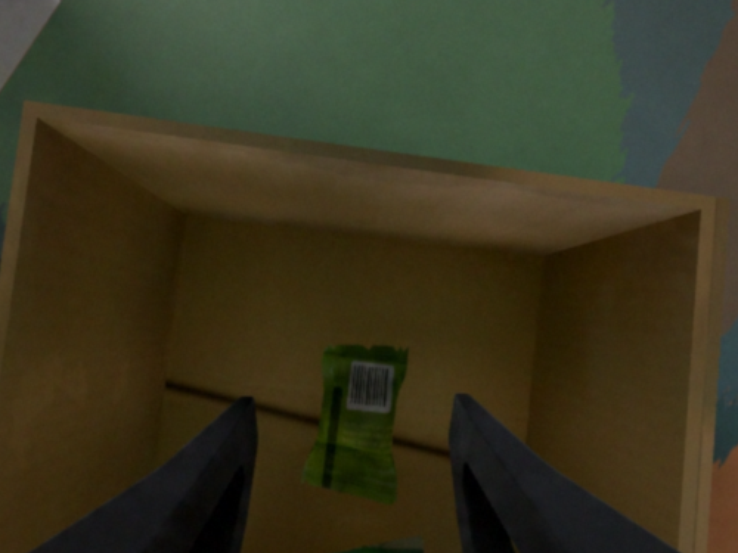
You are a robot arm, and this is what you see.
Tell me how far into the scene the spot at (363,279) sits, measured from the camera.
Answer:
Depth: 195 millimeters.
Which is the closer of the two, the spot at (197,280) or the spot at (55,168)?
Answer:
It looks like the spot at (55,168) is nearer.
Assess if the spot at (73,292) is at a larger distance from the camera than the green candy packet near (347,453). Answer yes or no.
Answer:
no
Please report the distance between the lens and the spot at (300,378).
Answer:
The spot at (300,378) sits about 191 millimeters away.
